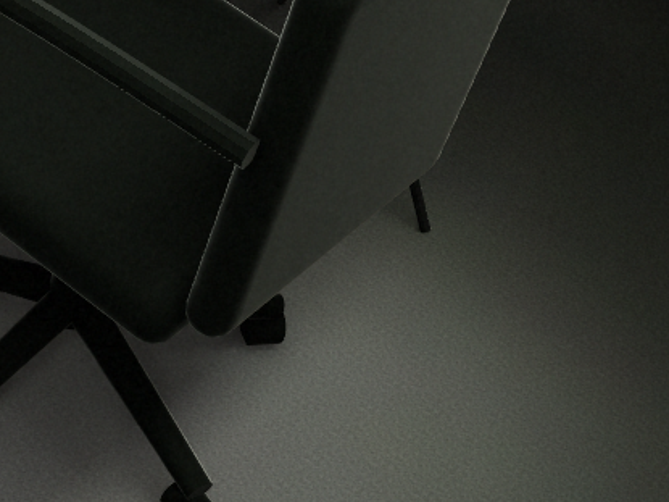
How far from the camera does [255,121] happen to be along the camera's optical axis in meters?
1.74

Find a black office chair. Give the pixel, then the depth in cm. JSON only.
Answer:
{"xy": [60, 57], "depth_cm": 212.3}

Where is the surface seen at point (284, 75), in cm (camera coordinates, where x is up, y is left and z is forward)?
(15.4, 4.4, 168.8)

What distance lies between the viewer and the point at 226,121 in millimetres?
1738

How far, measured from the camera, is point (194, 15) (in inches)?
88.46

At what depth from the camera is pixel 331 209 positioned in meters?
1.95

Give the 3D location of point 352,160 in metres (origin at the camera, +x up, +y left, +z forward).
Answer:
(0.089, -0.017, 1.909)

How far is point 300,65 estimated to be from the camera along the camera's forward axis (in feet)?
5.49

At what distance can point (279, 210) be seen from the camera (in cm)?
180.9

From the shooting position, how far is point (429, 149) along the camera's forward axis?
6.998 ft

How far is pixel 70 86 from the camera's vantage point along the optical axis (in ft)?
6.87
